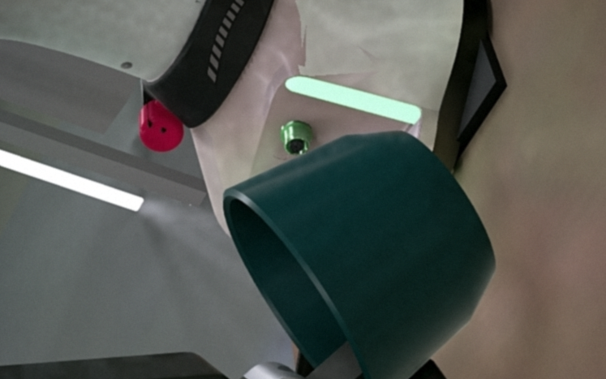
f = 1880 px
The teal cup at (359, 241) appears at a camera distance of 0.434 m.
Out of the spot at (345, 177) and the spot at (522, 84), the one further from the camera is the spot at (522, 84).
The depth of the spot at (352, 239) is 0.434 m.
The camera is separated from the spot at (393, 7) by 1.024 m.
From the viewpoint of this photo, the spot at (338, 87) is 1.006 m away.
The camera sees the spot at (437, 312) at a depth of 0.444 m.
